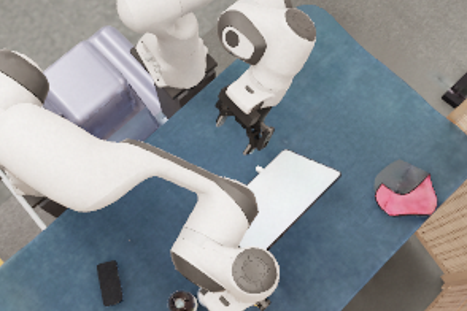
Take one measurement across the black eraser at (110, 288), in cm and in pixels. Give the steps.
Real size ~ 11.3 cm
Edge pixels: (106, 262), (114, 304)
Apparent size = sqrt((114 - 106)**2 + (304 - 262)**2) = 43 px
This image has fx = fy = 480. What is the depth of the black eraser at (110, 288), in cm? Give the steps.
Depth = focal length * real size / apparent size = 480 * 11.3 / 43 = 126.1 cm
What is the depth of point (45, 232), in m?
1.318
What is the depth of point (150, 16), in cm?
105.5
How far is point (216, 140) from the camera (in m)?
1.375
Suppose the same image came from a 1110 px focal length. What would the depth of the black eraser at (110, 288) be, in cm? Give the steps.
Depth = focal length * real size / apparent size = 1110 * 11.3 / 43 = 291.7 cm
